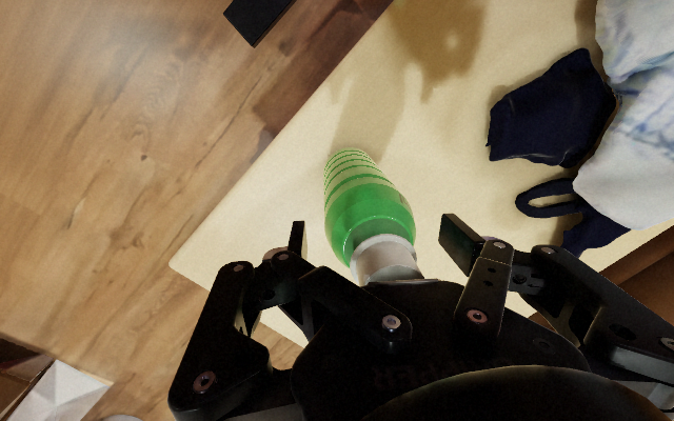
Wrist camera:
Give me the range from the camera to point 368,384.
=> roughly 6.3 centimeters
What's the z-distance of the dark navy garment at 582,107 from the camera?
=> roughly 24.9 centimeters
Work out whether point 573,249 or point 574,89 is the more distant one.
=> point 573,249
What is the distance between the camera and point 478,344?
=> roughly 7.0 centimeters
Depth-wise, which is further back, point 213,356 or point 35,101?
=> point 35,101
